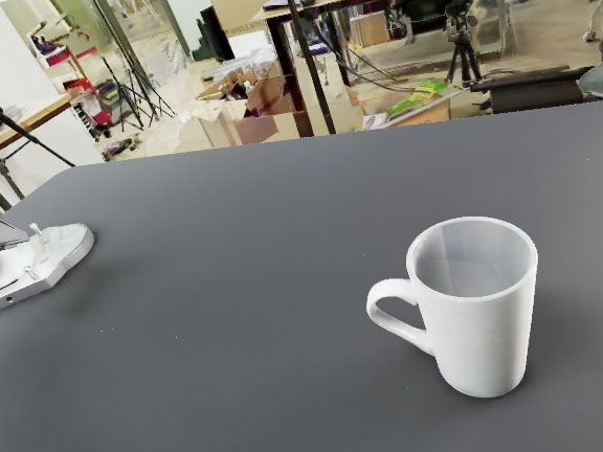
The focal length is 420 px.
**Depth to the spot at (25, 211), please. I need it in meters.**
Around 0.977 m

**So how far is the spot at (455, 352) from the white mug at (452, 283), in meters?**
Around 0.067 m

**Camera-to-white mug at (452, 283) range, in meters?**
Around 0.350 m

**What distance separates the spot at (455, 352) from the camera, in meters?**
Around 0.301 m

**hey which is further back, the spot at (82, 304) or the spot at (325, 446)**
The spot at (82, 304)

